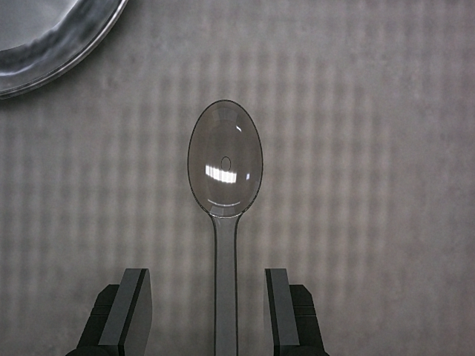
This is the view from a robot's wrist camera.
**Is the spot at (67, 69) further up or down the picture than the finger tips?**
In the picture, the spot at (67, 69) appears further up.

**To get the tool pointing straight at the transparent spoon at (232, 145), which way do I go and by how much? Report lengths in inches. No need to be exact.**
Right: 0 inches, up: 1 inch.

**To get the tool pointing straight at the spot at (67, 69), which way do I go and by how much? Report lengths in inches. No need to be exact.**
Left: 2 inches, up: 2 inches.

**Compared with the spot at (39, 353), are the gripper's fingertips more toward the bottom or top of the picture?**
The gripper's fingertips are closer to the top edge than the spot at (39, 353).

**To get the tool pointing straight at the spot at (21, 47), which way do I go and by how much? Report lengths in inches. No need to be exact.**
Left: 3 inches, up: 2 inches.

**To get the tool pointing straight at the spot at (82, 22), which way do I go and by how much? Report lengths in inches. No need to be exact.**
Left: 2 inches, up: 3 inches.

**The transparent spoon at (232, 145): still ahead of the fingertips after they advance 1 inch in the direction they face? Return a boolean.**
True

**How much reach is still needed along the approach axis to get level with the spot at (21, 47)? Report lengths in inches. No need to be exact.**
~3 inches.

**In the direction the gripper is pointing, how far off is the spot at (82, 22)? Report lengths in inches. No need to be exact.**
~3 inches.

